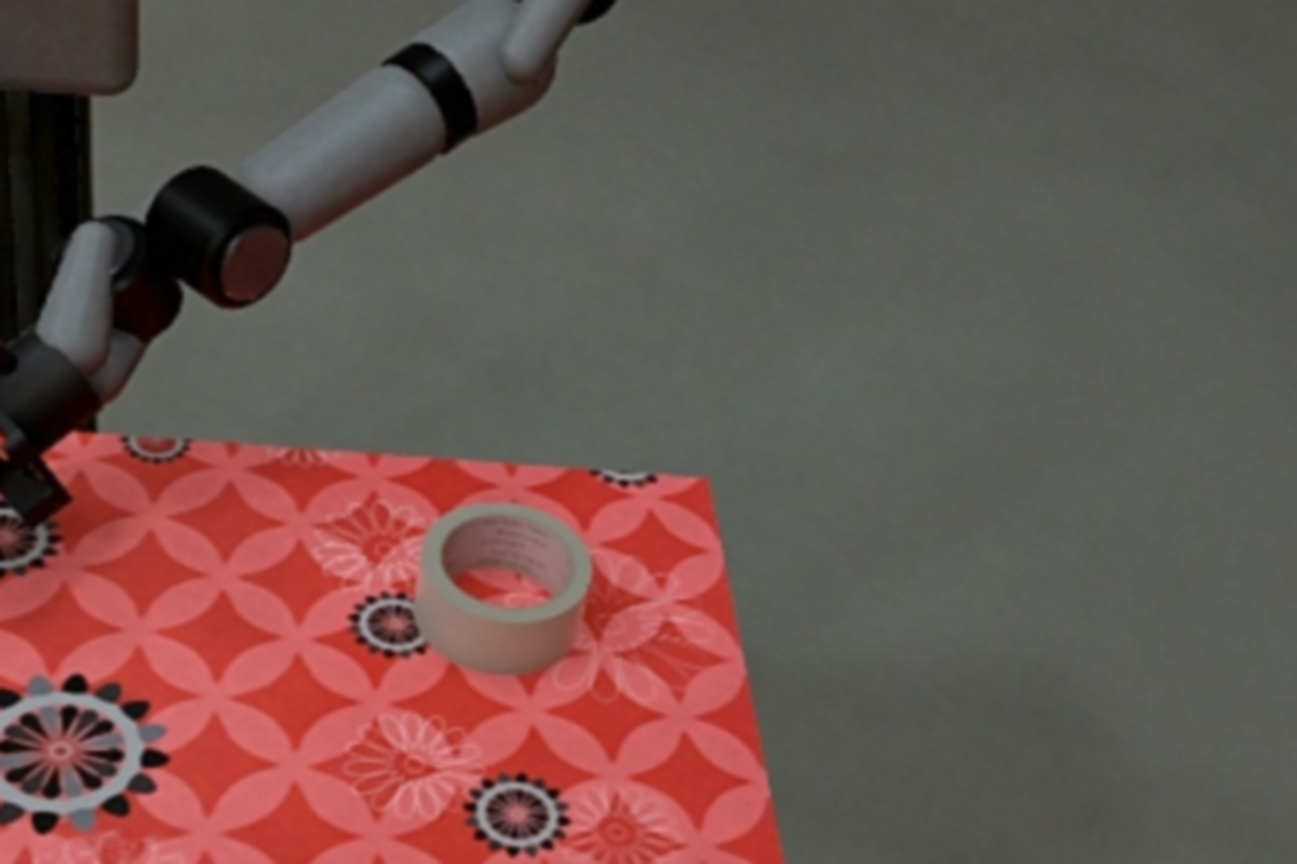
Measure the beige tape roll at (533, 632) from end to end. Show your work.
True size ≈ 9.7 cm
Endpoints: (418, 572), (584, 605)
Apparent size = √((584 - 418)² + (605 - 572)²) = 169 px
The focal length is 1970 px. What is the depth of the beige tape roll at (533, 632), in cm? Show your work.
Depth = focal length · true size / apparent size = 1970 · 9.7 / 169 = 113.1 cm
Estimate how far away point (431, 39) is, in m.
1.159
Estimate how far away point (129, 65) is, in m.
1.328
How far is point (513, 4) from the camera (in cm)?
118.1
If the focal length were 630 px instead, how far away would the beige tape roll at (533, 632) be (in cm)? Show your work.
Depth = focal length · true size / apparent size = 630 · 9.7 / 169 = 36.2 cm
